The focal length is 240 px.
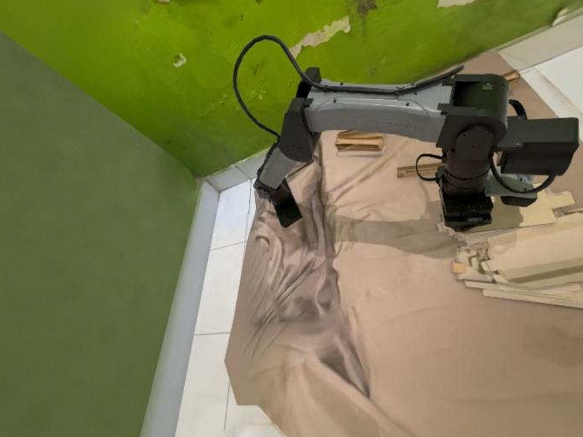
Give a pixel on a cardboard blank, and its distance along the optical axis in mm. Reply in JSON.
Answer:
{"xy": [507, 254], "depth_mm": 426}

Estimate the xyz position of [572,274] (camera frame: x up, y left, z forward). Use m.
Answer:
(-0.085, -0.428, 0.369)

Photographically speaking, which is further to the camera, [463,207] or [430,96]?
[463,207]

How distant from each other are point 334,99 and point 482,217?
12.40 inches

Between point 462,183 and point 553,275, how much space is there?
205 mm

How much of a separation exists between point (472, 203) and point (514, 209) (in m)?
0.117

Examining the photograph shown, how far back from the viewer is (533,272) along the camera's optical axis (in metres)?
0.393

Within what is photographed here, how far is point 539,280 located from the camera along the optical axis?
1.266ft

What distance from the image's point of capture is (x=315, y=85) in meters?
0.338

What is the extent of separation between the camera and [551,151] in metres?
0.285

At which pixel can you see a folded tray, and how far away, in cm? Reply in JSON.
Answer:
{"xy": [347, 142], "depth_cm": 71.1}

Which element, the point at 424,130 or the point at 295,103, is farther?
the point at 295,103

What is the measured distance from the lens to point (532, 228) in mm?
417

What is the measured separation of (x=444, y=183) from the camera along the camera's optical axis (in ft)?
1.304

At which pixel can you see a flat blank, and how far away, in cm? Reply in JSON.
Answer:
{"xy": [520, 298], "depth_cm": 40.4}

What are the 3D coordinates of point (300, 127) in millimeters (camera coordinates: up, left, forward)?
(136, -16, 364)

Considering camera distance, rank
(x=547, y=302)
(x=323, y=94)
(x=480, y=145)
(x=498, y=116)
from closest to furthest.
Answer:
(x=498, y=116)
(x=480, y=145)
(x=323, y=94)
(x=547, y=302)

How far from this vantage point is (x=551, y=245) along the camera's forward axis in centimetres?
39.9

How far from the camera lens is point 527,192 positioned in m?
0.320
